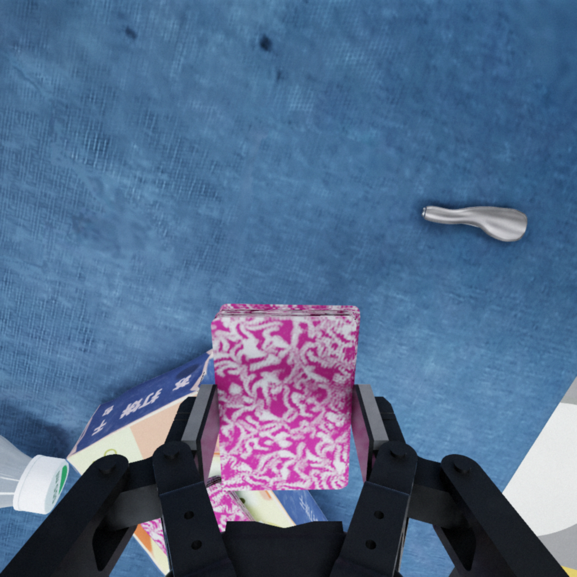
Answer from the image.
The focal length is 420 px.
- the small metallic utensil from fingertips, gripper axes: right by 12cm / up by 6cm / forward by 9cm
